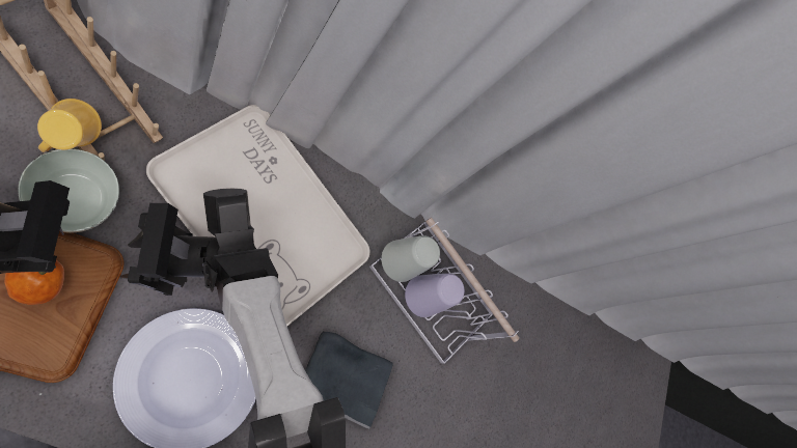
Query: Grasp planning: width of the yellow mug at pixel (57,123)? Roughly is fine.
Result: 4 inches
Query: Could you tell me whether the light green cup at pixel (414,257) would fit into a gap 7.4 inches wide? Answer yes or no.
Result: yes
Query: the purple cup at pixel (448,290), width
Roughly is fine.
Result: 3 inches
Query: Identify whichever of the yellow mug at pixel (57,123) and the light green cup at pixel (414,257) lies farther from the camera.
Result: the light green cup
